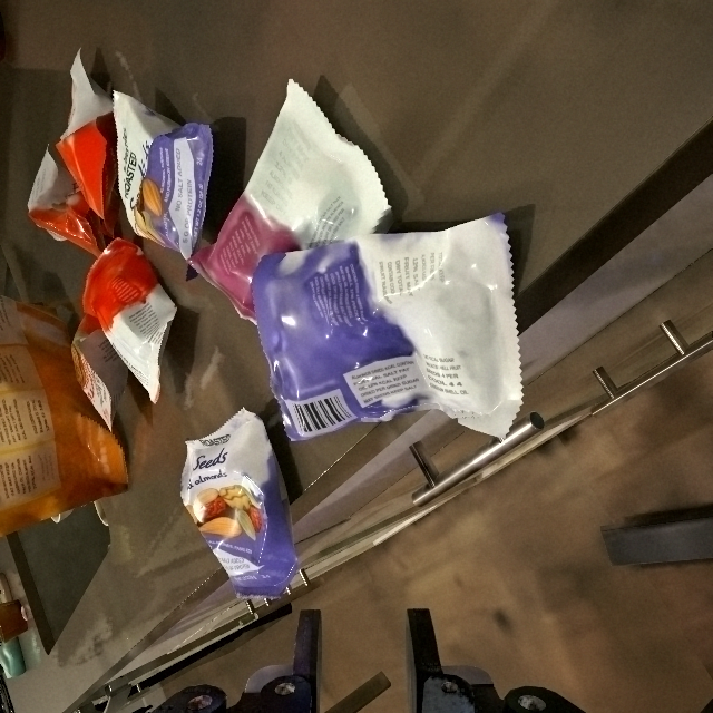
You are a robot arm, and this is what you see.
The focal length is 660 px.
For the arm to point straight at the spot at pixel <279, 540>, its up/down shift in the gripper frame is 1.2 cm down.
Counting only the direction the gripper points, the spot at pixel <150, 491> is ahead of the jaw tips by 32.3 cm.
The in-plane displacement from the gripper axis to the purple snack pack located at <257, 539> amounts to 5.3 cm left and 1.4 cm down.
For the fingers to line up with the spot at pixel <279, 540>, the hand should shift 4.1 cm left.
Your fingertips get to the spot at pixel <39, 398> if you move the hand 25.2 cm left, 3.3 cm up and 31.6 cm forward.
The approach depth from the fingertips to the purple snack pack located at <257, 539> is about 13.0 cm.
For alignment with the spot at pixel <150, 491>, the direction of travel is left.
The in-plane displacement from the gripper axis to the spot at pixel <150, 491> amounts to 16.8 cm left and 4.4 cm down.
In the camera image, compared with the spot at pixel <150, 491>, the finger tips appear lower.
